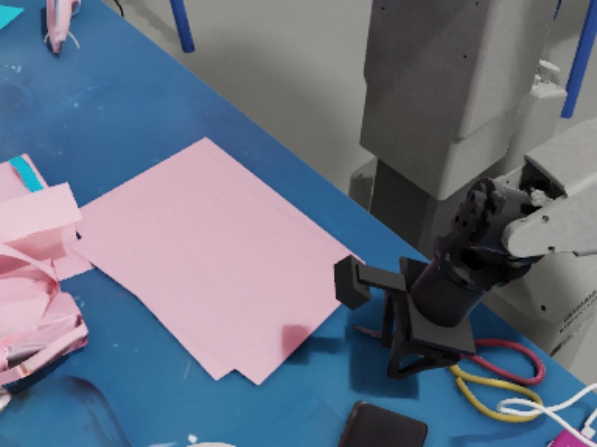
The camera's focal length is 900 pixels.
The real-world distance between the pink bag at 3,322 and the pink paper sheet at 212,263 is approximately 24.7 cm.
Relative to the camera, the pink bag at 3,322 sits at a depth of 92.1 cm.
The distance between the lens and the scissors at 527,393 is 95.0 cm.
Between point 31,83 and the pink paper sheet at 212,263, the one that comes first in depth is the pink paper sheet at 212,263.
